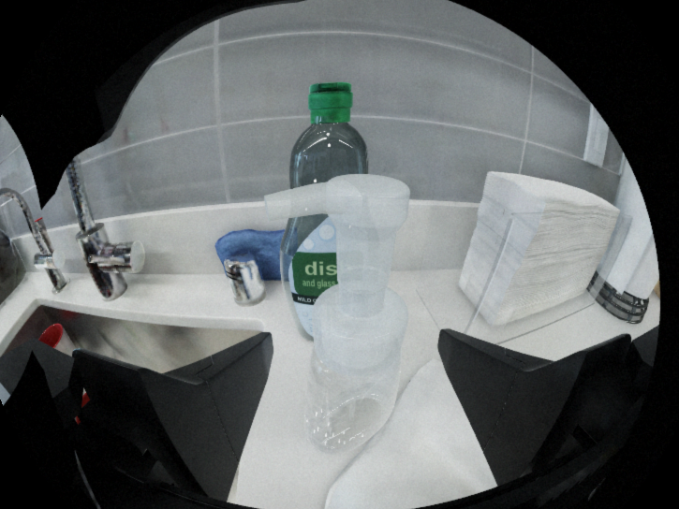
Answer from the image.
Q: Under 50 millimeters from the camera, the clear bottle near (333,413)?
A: no
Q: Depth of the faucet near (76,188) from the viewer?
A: 205 millimeters
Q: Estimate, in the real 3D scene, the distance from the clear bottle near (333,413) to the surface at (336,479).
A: 80 millimeters
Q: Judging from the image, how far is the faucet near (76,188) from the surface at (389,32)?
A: 435 millimeters
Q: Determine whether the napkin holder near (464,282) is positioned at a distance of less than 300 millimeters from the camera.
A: yes
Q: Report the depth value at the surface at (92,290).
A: 298 millimeters
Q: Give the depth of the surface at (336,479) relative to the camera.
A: 131 millimeters
